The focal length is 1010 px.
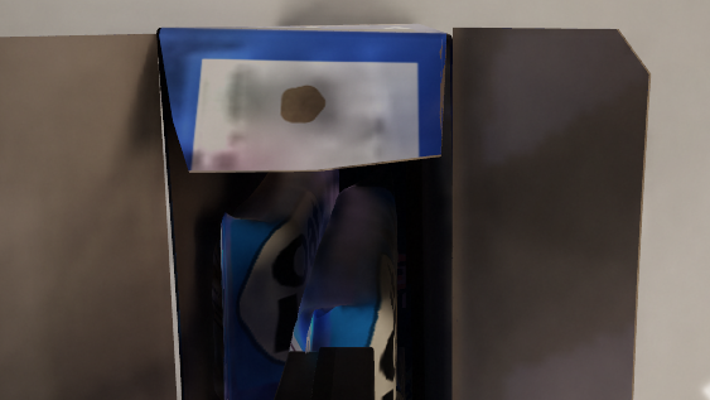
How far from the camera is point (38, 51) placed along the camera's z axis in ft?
0.435

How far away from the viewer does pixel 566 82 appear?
127 mm

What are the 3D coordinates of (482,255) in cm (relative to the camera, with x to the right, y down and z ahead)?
(1.8, 0.8, 14.2)

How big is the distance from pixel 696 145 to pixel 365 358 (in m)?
0.178

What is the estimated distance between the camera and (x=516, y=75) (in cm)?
13.3

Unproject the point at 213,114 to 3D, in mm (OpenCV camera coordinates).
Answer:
(-19, -11, 134)

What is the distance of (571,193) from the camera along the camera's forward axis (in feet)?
0.423

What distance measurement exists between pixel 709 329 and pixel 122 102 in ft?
0.678

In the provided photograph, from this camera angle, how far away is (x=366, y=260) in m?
0.179

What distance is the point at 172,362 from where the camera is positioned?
150 millimetres

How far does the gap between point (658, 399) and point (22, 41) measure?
223 millimetres

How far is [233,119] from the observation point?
13.3 cm

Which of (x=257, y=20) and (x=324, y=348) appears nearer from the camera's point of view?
(x=324, y=348)

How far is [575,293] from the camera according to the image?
13.1 cm

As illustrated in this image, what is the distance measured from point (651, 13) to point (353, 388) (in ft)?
0.613

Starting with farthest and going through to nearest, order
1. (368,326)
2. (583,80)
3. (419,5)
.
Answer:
(419,5) > (368,326) > (583,80)

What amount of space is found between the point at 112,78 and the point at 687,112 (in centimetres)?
18.7

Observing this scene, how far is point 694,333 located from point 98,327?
200 millimetres

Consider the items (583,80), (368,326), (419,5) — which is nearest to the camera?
(583,80)

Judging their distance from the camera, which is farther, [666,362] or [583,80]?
[666,362]

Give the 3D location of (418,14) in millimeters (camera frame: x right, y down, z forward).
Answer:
(17, -51, 277)

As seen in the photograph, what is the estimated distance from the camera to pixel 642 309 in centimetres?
28.9

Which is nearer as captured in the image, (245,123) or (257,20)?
(245,123)
